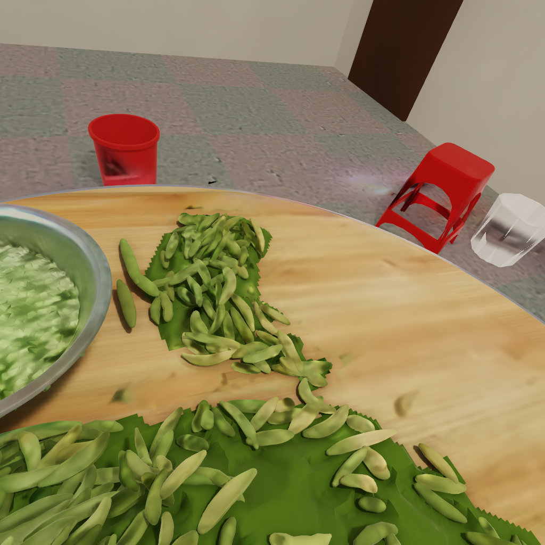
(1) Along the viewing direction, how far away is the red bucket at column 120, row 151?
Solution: The red bucket at column 120, row 151 sits about 145.4 cm away.
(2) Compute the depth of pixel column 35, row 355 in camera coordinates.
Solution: It's about 32.0 cm away.
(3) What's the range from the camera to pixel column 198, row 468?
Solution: Estimated at 24.2 cm.
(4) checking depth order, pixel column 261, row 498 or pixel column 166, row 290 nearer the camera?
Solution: That's pixel column 261, row 498.
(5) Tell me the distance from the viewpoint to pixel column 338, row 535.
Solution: 24.2 cm, roughly.
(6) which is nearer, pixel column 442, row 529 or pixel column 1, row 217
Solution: Pixel column 442, row 529 is nearer the lens.
